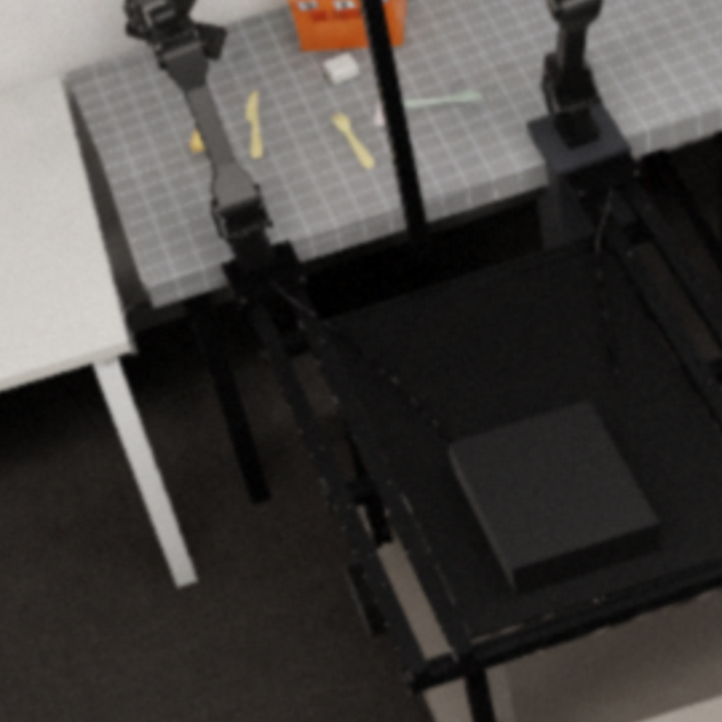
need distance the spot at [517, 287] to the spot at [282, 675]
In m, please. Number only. 0.92
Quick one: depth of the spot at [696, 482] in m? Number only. 3.43
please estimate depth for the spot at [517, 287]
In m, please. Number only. 3.75
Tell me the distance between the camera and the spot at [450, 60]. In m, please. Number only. 4.10
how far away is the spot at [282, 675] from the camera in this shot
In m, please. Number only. 4.18
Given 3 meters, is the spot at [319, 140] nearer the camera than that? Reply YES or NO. NO
